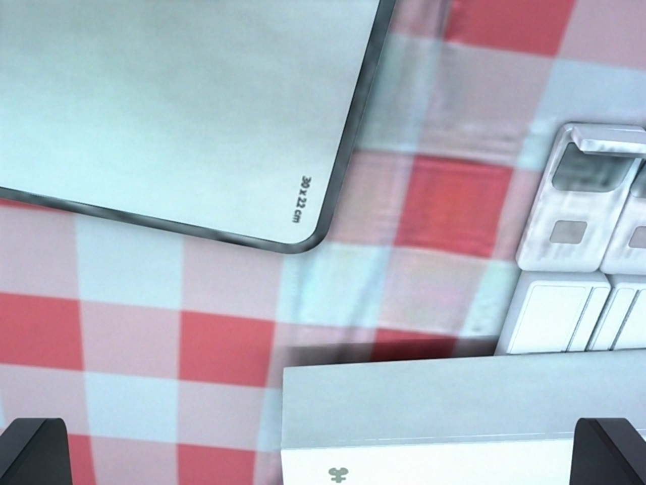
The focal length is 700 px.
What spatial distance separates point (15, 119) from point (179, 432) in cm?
16.6

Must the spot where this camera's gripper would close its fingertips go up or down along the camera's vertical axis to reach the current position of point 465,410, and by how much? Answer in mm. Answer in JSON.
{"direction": "down", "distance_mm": 27}

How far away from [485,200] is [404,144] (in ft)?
0.129

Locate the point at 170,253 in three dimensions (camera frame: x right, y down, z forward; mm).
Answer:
(-60, 4, 278)

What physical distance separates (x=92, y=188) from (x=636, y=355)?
0.222m

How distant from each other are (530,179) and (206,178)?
0.119m

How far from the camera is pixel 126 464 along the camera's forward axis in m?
0.347

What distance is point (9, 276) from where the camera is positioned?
28.4 cm

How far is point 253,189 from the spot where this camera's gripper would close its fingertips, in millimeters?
145

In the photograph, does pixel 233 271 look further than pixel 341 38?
Yes

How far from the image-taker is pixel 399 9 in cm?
22.6

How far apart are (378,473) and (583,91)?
0.154 m

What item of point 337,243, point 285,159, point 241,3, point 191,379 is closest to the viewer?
point 241,3

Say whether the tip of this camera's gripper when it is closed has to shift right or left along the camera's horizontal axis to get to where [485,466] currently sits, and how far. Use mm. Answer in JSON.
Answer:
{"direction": "right", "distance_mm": 60}

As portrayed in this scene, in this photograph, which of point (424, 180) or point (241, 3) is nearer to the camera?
point (241, 3)

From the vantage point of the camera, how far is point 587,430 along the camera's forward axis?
0.112 m

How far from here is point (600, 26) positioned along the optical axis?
0.229 metres

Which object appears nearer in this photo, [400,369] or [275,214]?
[275,214]

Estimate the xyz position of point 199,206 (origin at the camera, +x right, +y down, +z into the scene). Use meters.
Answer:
(-0.046, -0.013, 0.261)

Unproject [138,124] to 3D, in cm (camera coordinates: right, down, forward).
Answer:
(-6.4, -4.1, 24.3)

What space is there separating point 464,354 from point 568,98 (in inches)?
4.73

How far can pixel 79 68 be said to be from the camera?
0.232m

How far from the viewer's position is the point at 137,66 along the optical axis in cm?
23.2

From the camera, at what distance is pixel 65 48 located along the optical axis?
0.748 feet

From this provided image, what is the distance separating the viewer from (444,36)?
230 millimetres

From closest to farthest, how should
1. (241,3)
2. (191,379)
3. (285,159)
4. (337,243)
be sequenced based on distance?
(241,3), (285,159), (337,243), (191,379)

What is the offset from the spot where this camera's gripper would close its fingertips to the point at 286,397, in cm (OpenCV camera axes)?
(-1.4, 2.4, 15.0)
